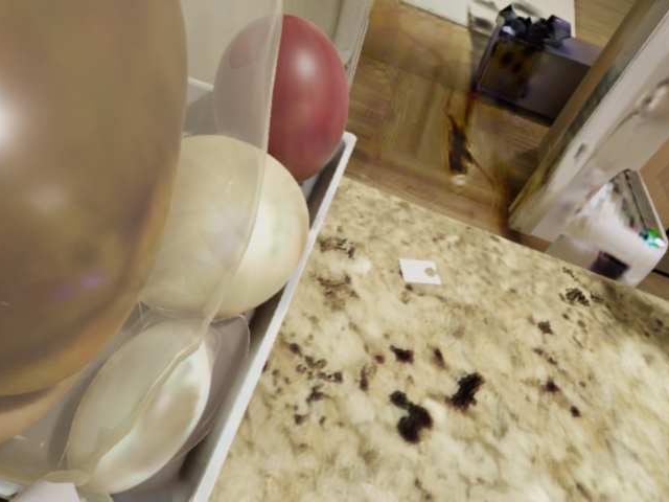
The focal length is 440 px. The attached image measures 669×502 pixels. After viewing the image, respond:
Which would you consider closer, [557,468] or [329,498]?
[329,498]

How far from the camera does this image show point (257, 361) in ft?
0.665

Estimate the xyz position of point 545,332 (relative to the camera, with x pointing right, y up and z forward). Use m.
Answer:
(0.144, -0.055, 0.298)

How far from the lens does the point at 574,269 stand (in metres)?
0.349

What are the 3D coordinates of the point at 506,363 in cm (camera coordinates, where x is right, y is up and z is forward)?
(10.8, -7.0, 27.3)

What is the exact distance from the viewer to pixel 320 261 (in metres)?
0.294

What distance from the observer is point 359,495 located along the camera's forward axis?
206 millimetres

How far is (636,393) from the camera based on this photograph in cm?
28.0

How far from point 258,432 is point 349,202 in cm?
18.4

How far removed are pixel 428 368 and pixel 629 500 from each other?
125 millimetres

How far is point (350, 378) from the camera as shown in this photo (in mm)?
244

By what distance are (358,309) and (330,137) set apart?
110mm

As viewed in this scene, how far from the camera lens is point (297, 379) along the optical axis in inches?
9.33

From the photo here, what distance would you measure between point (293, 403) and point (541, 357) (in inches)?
6.53

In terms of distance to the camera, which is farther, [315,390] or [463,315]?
[463,315]

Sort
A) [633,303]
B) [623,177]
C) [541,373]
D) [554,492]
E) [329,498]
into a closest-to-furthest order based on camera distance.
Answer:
1. [329,498]
2. [554,492]
3. [541,373]
4. [633,303]
5. [623,177]

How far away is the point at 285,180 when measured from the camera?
22.5 centimetres
